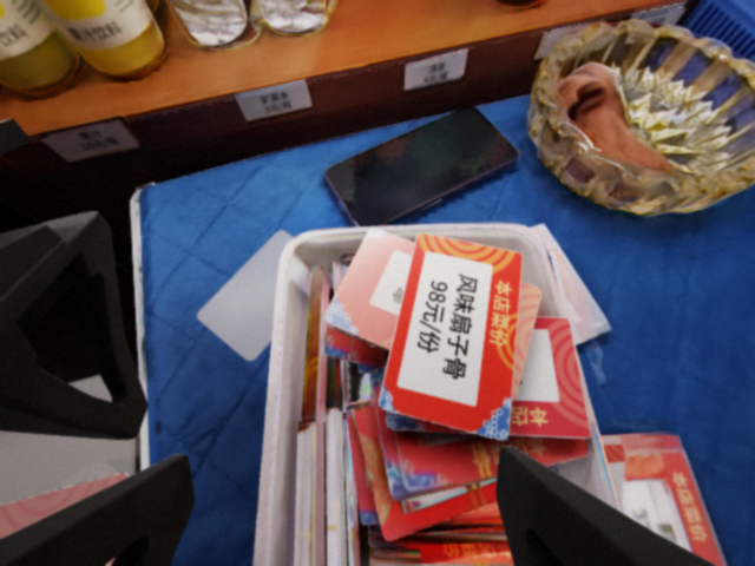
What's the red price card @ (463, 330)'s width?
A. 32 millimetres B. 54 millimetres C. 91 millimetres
B
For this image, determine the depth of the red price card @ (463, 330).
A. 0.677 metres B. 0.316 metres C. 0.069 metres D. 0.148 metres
D
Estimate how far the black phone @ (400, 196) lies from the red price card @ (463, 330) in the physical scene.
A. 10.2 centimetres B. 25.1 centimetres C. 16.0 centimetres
C
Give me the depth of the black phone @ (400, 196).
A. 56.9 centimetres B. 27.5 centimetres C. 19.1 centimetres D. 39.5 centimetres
B
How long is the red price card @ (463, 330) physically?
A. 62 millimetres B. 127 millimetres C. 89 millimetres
C
